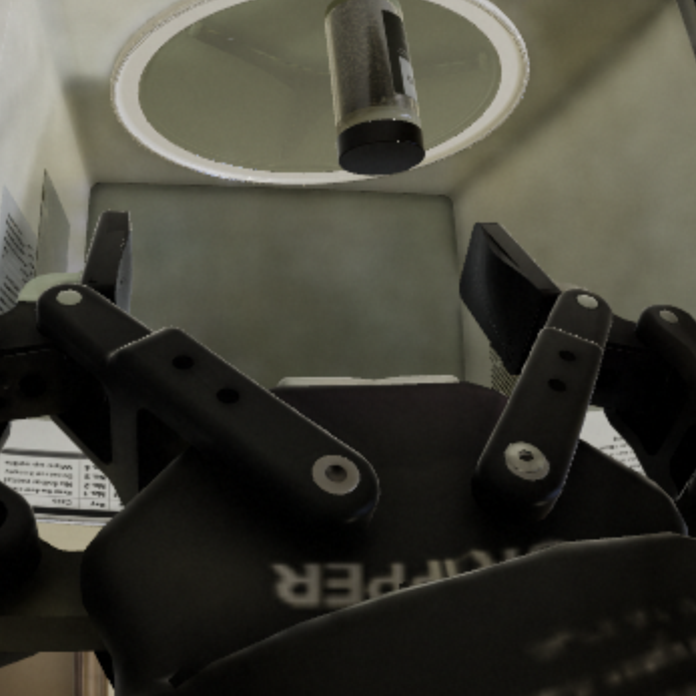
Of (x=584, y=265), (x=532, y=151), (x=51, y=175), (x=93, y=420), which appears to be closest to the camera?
(x=93, y=420)

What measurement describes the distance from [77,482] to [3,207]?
0.130 m

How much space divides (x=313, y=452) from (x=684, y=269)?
330 millimetres

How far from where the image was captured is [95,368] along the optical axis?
9.4cm

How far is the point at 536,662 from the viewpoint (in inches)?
1.55

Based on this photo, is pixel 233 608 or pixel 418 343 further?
pixel 418 343

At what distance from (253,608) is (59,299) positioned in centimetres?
6.4

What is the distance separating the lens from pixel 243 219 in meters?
0.579

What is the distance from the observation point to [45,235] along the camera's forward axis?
0.345 meters

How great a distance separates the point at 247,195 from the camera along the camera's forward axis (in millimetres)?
583

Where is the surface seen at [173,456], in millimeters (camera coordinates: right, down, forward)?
(-27, 18, 103)

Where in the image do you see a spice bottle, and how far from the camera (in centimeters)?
[360,67], 30.4 centimeters

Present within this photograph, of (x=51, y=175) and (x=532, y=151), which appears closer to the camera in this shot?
(x=51, y=175)

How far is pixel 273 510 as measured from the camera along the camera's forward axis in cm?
7.9

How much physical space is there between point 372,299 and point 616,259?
0.253 metres

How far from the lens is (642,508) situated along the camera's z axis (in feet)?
0.287

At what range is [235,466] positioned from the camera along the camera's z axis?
0.079 m

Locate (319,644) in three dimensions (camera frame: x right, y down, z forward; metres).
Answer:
(-0.001, 0.021, 0.044)
